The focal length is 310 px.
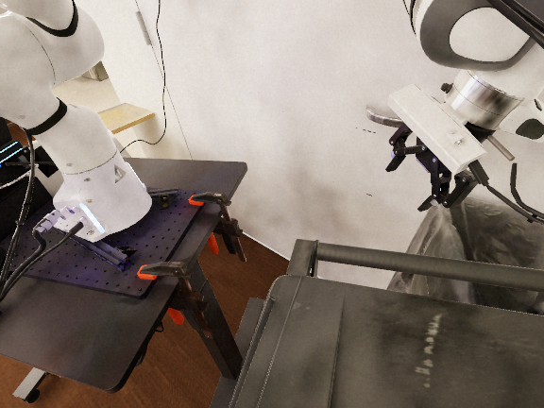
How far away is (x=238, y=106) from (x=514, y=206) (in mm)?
977

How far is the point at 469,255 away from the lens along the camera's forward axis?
784 millimetres

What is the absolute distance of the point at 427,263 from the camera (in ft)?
1.348

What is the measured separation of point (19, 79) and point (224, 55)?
0.731m

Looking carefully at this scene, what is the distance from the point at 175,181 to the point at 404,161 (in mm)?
618

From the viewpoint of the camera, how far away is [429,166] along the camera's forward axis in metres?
0.490

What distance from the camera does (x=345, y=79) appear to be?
2.656 ft

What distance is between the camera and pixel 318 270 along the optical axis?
1.455 m

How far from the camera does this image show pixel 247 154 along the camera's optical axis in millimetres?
1301

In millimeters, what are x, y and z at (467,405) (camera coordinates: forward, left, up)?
(283, -175, -180)

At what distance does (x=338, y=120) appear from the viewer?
0.896 meters

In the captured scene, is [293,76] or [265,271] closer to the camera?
[293,76]

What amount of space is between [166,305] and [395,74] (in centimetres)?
69.1

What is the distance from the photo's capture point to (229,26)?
0.970 metres

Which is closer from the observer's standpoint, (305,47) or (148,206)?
(148,206)

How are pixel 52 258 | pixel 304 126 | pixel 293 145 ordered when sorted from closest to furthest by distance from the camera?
1. pixel 52 258
2. pixel 304 126
3. pixel 293 145

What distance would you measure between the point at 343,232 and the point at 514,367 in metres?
0.870

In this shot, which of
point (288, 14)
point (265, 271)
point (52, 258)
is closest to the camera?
point (52, 258)

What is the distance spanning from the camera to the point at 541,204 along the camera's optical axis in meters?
0.682

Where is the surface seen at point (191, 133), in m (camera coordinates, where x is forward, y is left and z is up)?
(1.528, 0.400, 0.347)

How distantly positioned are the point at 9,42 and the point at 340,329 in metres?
0.573

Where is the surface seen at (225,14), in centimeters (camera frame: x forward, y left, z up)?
(95.1, 14.4, 58.0)

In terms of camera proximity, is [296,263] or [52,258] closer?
[296,263]
